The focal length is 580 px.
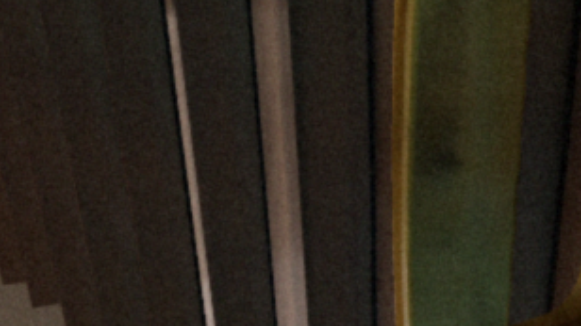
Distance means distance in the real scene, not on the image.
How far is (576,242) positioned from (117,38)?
1128mm

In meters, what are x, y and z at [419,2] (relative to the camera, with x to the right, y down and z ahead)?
(0.035, -0.042, 0.155)

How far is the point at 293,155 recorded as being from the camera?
102.6 centimetres

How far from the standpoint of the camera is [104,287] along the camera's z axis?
6.146 ft

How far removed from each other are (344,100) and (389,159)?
125 millimetres

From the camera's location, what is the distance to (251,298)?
4.433 feet

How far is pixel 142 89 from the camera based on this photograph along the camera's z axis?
1496 mm

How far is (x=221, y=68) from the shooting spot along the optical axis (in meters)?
1.233

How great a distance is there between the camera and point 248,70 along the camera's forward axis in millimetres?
1245

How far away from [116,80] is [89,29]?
319 mm

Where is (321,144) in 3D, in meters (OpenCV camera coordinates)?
(0.060, -0.030, 1.001)

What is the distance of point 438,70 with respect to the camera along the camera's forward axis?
0.521 feet

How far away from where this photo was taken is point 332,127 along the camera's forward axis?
3.278ft

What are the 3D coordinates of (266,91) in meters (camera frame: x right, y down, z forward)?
(-0.036, -0.137, 1.185)

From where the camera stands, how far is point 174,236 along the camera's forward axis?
1585mm
